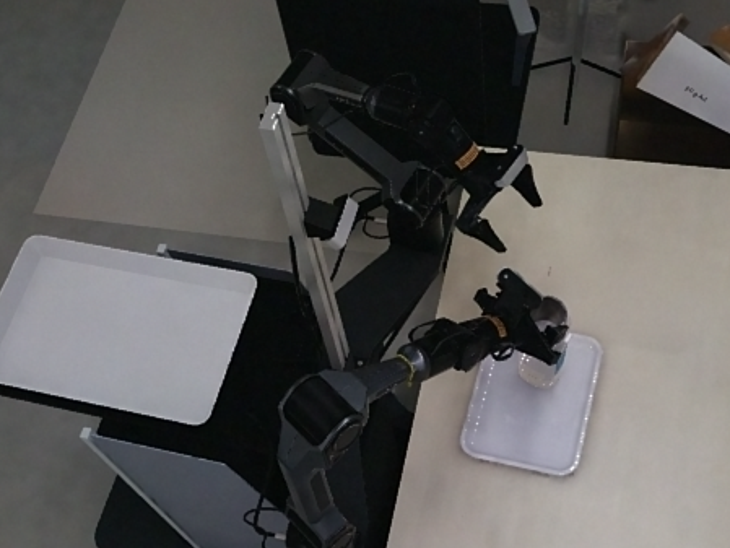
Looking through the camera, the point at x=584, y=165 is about 2.18 metres away.
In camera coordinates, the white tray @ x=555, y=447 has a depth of 1.88 metres.
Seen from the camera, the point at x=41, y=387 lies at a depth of 2.04 metres.
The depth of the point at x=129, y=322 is 2.09 metres.
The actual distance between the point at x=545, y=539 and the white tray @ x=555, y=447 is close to 0.15 metres.
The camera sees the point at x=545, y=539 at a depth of 1.80 metres.
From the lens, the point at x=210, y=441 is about 1.97 metres away.
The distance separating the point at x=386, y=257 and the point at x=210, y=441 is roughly 0.45 metres.
